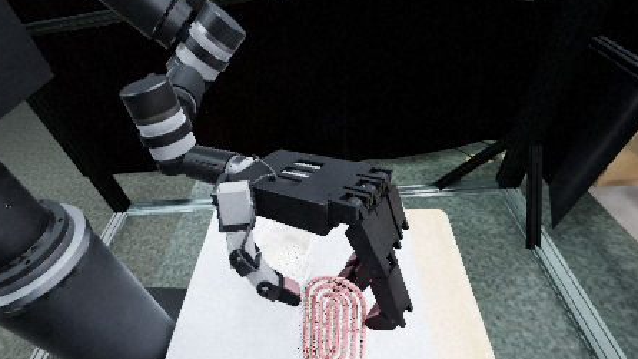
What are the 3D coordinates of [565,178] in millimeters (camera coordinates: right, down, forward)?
(1033, -2, 1555)

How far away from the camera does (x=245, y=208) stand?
329 millimetres

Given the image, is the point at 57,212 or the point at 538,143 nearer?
the point at 57,212

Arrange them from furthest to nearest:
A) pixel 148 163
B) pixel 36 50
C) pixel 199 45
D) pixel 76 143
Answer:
pixel 148 163 → pixel 76 143 → pixel 199 45 → pixel 36 50

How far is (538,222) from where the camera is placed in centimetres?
149.9

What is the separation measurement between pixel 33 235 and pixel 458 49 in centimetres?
166.9

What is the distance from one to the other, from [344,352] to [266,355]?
0.305 metres

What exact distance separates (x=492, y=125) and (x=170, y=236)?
186.3 centimetres

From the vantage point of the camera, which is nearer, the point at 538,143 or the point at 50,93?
the point at 50,93

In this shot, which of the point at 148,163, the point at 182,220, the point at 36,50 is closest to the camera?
the point at 36,50

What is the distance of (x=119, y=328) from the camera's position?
1.587 feet

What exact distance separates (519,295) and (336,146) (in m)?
1.082

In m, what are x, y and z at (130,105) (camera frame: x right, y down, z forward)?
(-0.250, -0.098, 0.401)

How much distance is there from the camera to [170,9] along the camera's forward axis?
1.967 feet

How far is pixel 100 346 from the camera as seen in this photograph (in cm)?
46.7

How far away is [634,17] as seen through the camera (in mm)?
1239

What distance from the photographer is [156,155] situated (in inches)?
17.58

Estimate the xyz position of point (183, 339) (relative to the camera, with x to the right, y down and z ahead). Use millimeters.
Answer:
(-279, 325, 617)

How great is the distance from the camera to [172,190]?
1958 millimetres

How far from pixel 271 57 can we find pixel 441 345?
1348 mm

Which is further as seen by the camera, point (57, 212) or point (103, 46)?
point (103, 46)

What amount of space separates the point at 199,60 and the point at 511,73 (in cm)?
160.1

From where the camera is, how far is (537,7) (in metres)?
1.523
